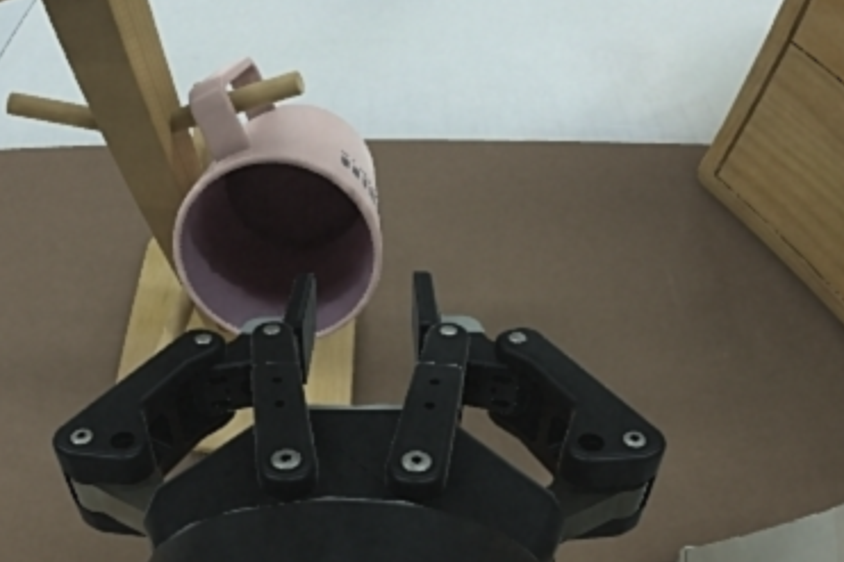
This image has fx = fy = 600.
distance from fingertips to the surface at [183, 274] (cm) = 7.2
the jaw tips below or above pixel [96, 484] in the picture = above
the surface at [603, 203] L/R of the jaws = right
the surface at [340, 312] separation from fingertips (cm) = 3.4
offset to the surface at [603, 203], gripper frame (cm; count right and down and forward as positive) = (18.9, 5.3, 25.7)
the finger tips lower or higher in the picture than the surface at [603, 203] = lower
